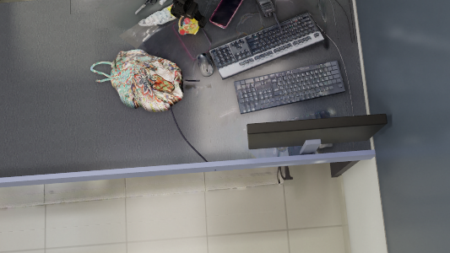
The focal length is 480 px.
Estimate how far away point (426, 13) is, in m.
1.250
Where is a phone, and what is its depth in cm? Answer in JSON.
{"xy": [219, 16], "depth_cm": 207.9}
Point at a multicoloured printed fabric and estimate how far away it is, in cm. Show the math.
Pixel: (147, 76)
Opposite edges: (127, 106), (148, 54)
Size in the image = √((148 − 127)² + (106 − 54)²) = 56 px
Actual size ≈ 23.7 cm
Distance from the camera = focal length × actual size / size in the image = 480 × 23.7 / 56 = 203.1 cm
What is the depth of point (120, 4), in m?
2.105
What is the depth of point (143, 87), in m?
1.958
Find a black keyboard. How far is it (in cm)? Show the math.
Pixel: (316, 78)
Opposite edges: (237, 97), (340, 75)
Size in the image = √((340 − 237)² + (97 − 75)²) = 105 px
Actual size ≈ 44.1 cm
Distance from the camera = focal length × actual size / size in the image = 480 × 44.1 / 105 = 201.6 cm
